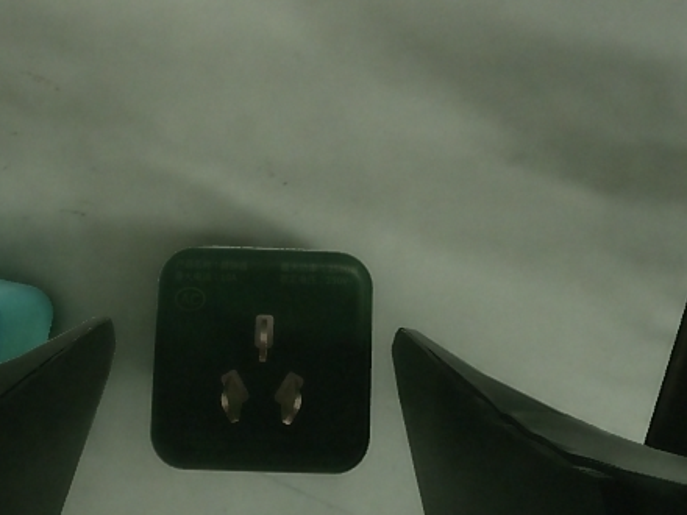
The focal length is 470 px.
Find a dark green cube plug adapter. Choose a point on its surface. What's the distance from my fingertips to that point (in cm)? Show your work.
Where the fingertips would meet: pixel (256, 319), depth ≈ 13.7 cm
Dark green cube plug adapter: pixel (269, 319), depth ≈ 12.1 cm
Forward = object depth − fingertip depth = 12.1 − 13.7 = -1.6 cm
Right of the fingertips ≈ 0.4 cm
Down from the fingertips ≈ -0.4 cm
Distance = √(forward² + right² + down²) = √((-1.6)² + 0.4² + (-0.4)²) = 1.7 cm
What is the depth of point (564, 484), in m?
0.064
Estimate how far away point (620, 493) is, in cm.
5.7
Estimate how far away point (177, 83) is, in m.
0.185
